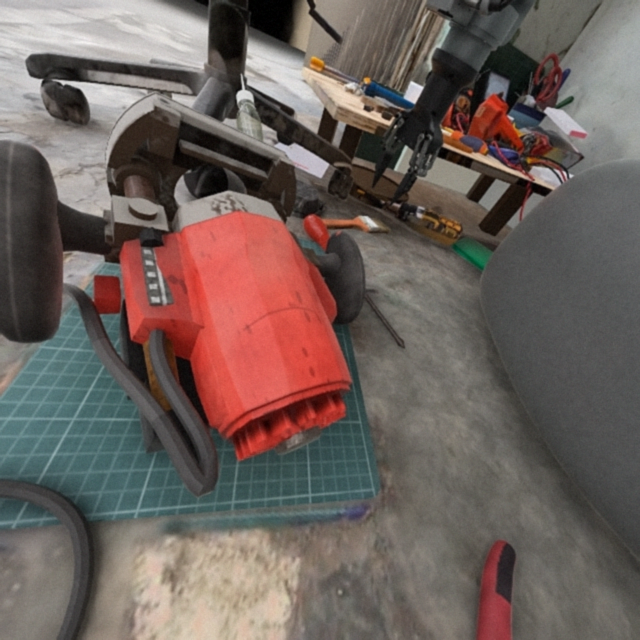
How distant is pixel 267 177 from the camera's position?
26.7 cm

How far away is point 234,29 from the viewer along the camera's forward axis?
456mm

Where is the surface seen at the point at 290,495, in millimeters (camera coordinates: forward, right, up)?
(190, -21, -126)

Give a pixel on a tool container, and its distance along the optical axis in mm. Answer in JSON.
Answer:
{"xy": [532, 114], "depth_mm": 867}

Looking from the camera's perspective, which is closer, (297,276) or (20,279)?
(20,279)

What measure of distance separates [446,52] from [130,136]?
1.313ft

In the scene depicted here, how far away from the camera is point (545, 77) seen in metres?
0.882

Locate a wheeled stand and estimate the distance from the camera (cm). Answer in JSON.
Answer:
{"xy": [222, 71], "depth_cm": 49.0}

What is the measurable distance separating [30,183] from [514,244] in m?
0.465

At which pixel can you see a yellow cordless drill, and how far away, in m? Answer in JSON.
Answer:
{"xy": [425, 219], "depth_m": 0.620}

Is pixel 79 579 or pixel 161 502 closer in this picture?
pixel 79 579

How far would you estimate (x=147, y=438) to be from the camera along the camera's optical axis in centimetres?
16.8

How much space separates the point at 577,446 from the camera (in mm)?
219

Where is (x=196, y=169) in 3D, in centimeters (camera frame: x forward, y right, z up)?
(38.5, -18.0, 22.0)

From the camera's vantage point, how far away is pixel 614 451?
0.643 ft

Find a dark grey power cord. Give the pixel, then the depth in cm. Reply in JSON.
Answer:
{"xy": [204, 483], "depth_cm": 11.3}

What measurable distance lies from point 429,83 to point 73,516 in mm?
582

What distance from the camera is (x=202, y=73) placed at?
49.4 cm

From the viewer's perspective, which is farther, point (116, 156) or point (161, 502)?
point (116, 156)

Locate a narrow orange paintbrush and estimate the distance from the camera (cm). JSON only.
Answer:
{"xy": [362, 222], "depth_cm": 55.9}

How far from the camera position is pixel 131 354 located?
170mm

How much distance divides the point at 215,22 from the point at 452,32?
1.284 ft
